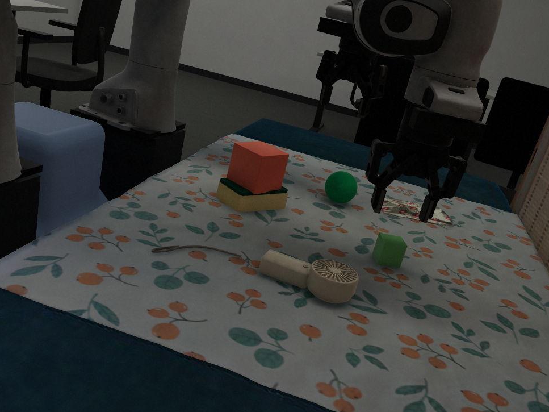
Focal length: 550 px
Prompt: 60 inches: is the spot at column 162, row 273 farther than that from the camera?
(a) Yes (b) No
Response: (b)

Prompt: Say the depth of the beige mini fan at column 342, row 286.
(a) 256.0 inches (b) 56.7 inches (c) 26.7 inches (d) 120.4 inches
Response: (c)

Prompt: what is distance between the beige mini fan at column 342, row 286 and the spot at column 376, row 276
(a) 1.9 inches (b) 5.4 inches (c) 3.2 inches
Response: (b)

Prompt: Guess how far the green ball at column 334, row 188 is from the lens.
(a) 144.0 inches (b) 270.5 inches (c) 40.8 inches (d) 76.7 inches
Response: (c)

